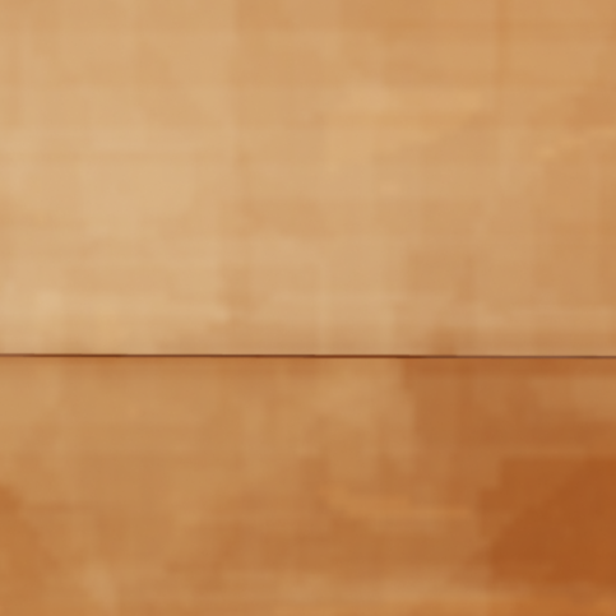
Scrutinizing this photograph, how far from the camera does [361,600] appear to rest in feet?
0.316

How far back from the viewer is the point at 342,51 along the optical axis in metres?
0.079

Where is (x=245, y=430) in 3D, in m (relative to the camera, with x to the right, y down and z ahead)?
(-0.007, 0.014, 0.089)

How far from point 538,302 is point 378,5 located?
3.5 centimetres

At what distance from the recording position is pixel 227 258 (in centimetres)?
8.5

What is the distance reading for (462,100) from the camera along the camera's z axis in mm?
80

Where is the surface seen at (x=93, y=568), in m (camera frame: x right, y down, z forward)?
(-0.025, 0.030, 0.096)

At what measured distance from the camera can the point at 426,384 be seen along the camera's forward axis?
0.286ft

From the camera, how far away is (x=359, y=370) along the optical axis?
0.284 feet

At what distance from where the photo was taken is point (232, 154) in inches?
3.23

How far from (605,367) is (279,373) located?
1.38 inches

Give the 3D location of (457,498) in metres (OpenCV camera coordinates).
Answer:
(0.017, 0.022, 0.092)

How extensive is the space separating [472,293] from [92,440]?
4.5cm

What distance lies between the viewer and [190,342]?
87 mm

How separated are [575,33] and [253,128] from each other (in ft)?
0.110

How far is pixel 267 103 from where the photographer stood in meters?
0.081
